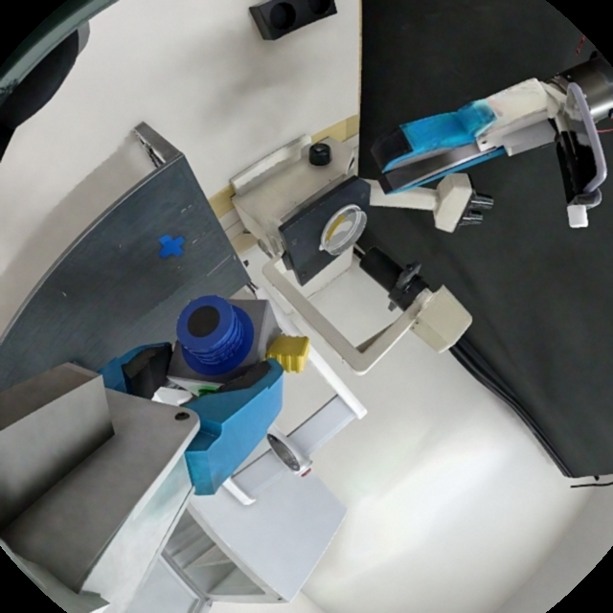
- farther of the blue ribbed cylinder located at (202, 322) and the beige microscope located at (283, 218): the beige microscope
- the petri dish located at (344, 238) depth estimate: 44.9 centimeters
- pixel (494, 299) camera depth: 66.5 centimeters
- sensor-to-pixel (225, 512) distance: 35.6 centimeters
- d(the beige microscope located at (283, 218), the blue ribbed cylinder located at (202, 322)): 31.2 centimeters
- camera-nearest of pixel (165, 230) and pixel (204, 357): pixel (204, 357)
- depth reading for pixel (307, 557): 35.9 centimeters
